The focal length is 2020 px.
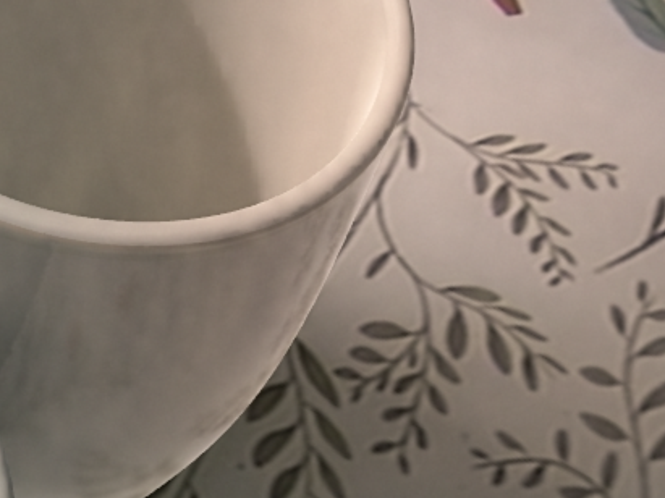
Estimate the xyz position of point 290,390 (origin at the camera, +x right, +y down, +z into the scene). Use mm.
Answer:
(-7, 25, 362)

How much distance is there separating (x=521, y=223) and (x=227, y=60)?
0.093m

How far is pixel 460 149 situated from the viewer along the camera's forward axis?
40.3cm

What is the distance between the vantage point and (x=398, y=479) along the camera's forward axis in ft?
1.168

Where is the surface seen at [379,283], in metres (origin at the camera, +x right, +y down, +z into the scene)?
(0.009, 0.007, 0.380)

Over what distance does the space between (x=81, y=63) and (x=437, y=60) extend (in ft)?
0.337

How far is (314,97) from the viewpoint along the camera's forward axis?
0.309m

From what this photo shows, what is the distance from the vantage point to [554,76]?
42.0 cm

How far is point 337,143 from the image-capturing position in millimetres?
301

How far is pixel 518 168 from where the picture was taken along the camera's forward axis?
0.404 metres

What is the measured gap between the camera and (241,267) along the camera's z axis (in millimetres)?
259

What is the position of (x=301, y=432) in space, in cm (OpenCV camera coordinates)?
(-0.5, 3.2, 35.7)

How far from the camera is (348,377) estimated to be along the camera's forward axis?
1.202ft

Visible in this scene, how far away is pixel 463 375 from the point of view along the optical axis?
37.2 centimetres
